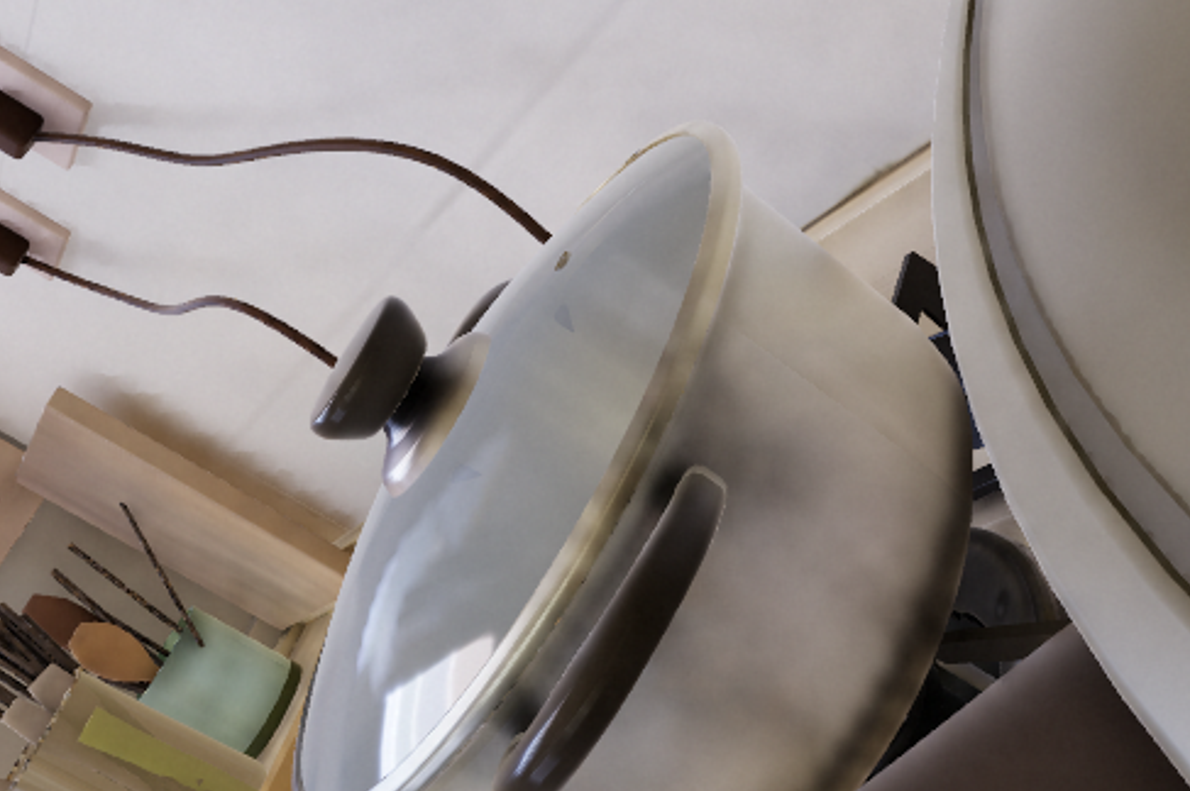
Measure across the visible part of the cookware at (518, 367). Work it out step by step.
Physical span ≈ 20.2 cm
Opposite edges: (293, 773), (640, 149)
Apparent span = √((640 - 293)² + (773 - 149)²) = 714 px
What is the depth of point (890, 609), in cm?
30.4
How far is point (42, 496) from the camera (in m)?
1.42
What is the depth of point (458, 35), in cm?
64.4
